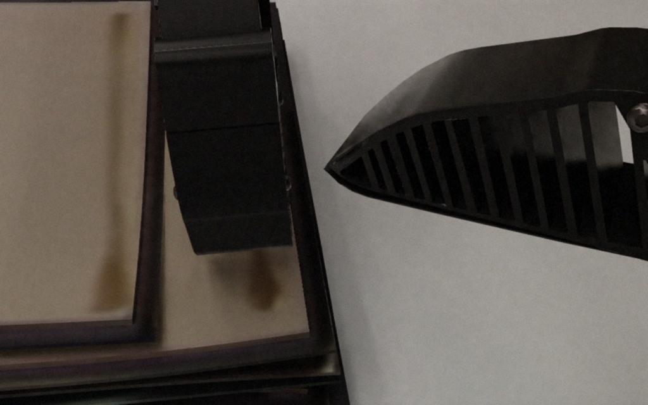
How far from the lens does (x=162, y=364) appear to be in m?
0.282

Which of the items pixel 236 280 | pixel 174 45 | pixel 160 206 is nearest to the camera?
pixel 174 45

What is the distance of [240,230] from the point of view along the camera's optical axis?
279 millimetres

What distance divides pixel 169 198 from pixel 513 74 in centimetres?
20.2

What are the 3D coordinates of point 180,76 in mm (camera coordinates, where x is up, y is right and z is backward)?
(29, -33, -244)

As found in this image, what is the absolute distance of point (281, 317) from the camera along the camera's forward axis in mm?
292

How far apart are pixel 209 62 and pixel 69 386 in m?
0.098

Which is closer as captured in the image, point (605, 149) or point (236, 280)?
point (605, 149)

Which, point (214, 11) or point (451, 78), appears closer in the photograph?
point (451, 78)

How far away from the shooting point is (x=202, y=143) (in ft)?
0.828

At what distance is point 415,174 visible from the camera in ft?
0.493

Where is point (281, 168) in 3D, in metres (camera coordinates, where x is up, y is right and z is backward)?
(0.008, -0.010, -0.258)

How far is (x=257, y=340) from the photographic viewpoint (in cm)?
28.6

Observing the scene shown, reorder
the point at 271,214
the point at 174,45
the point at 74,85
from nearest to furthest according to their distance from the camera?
the point at 174,45 < the point at 271,214 < the point at 74,85

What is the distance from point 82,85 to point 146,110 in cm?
2.7

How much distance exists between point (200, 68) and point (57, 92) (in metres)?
0.142

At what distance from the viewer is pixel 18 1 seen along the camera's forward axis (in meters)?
0.413

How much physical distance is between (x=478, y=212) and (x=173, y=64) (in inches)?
4.54

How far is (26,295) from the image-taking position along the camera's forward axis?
0.289 m

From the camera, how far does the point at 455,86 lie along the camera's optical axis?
0.489 ft

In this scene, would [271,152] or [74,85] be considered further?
[74,85]

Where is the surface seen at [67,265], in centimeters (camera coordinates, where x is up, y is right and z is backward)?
(-1.8, -7.3, -30.0)

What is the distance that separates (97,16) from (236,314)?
0.531 ft
